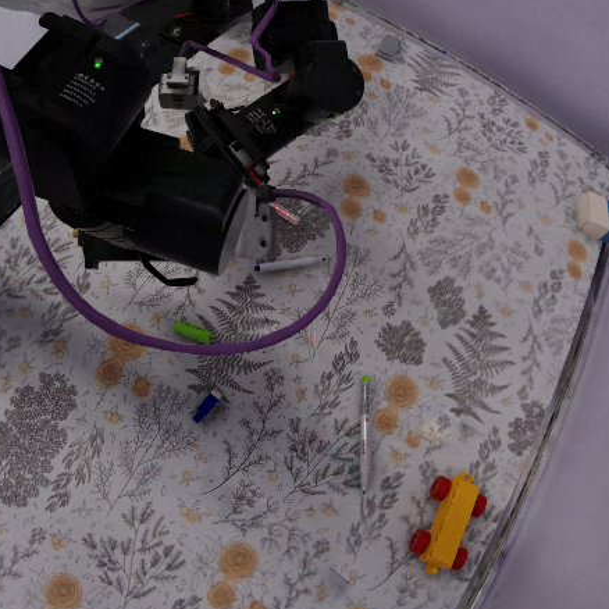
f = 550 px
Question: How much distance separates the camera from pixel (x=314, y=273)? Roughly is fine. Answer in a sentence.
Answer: Pixel (x=314, y=273) is at a depth of 0.67 m.

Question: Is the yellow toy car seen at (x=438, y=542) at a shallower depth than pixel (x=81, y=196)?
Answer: no

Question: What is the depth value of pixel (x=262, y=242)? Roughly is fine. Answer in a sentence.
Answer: The distance between the camera and pixel (x=262, y=242) comes out to 0.42 m.

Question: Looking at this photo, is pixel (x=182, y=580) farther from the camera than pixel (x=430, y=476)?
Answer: no

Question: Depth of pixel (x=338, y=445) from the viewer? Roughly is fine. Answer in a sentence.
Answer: In camera coordinates, pixel (x=338, y=445) has a depth of 0.59 m.

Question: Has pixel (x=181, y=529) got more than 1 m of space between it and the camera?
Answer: no

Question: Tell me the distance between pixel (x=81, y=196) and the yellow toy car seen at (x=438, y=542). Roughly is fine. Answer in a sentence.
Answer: The distance separating pixel (x=81, y=196) and the yellow toy car seen at (x=438, y=542) is roughly 0.47 m.

